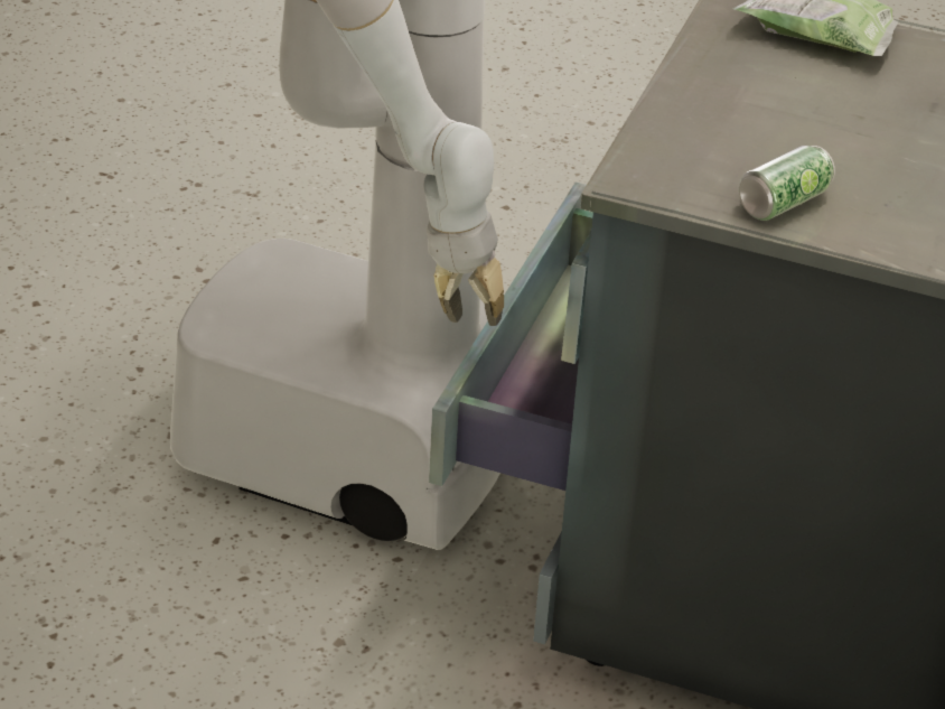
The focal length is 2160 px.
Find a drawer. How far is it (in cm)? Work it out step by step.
Pixel: (571, 333)
Opposite edges: (569, 362), (582, 244)
Apparent size = sqrt((582 - 569)^2 + (362 - 244)^2) = 119 px
Real size ≈ 16.4 cm
Depth = focal length * real size / apparent size = 2160 * 16.4 / 119 = 297.7 cm
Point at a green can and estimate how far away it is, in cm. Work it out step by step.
Pixel: (804, 174)
Opposite edges: (742, 203), (831, 159)
Apparent size = sqrt((831 - 742)^2 + (203 - 159)^2) = 99 px
Real size ≈ 13.0 cm
Depth = focal length * real size / apparent size = 2160 * 13.0 / 99 = 283.6 cm
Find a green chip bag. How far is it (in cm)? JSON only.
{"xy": [804, 6], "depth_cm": 301.2}
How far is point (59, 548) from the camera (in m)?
3.397
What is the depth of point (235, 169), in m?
4.269
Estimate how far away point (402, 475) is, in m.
3.324
